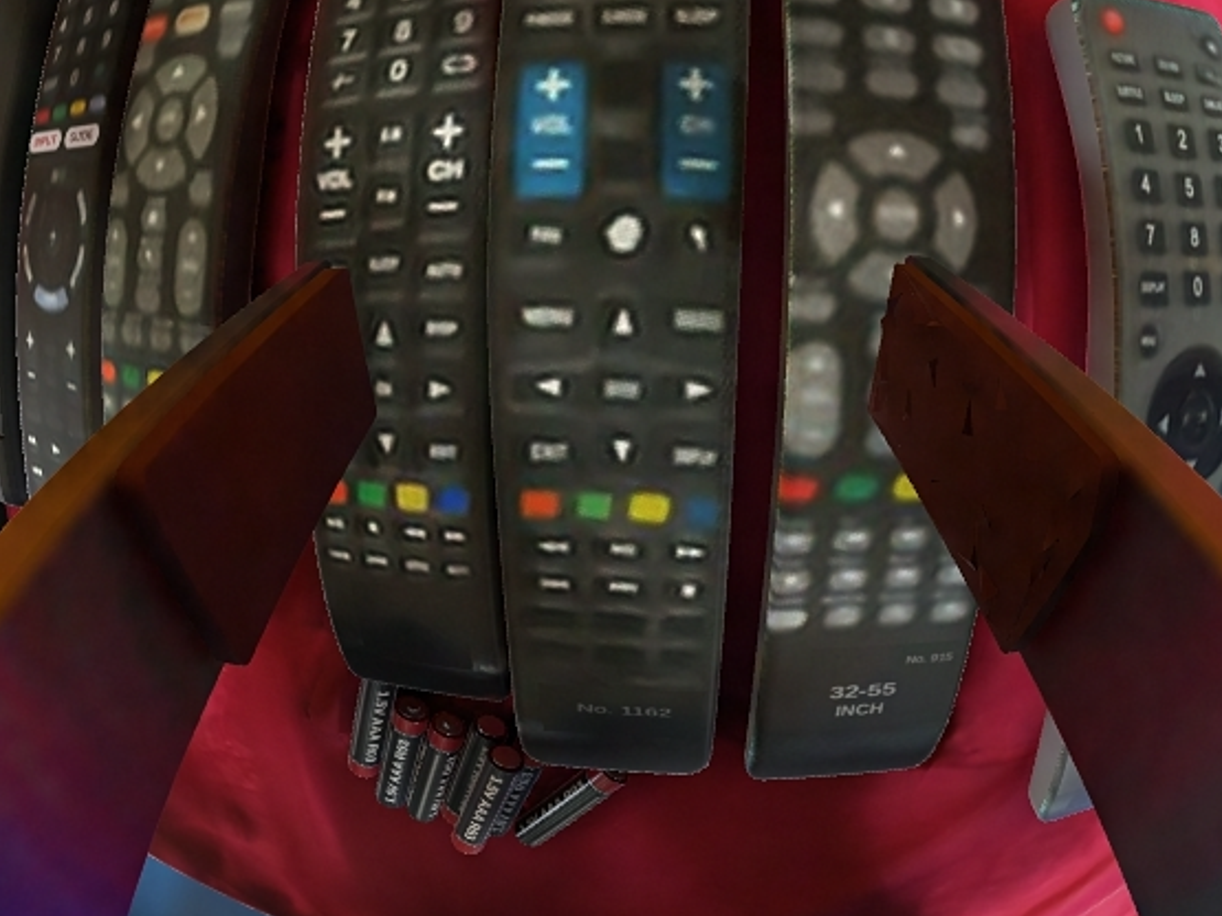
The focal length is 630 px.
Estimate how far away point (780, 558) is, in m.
0.12
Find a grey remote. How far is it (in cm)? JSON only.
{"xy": [1148, 78], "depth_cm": 9.0}
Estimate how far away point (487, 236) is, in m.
0.10
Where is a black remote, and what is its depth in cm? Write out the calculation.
Pixel: (628, 260)
Endpoints: (489, 256), (741, 266)
Size in the image = sqrt((741 - 489)^2 + (266 - 256)^2) = 252 px
Actual size ≈ 4.3 cm
Depth = focal length * actual size / size in the image = 630 * 4.3 / 252 = 10.8 cm
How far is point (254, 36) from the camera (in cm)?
9.9
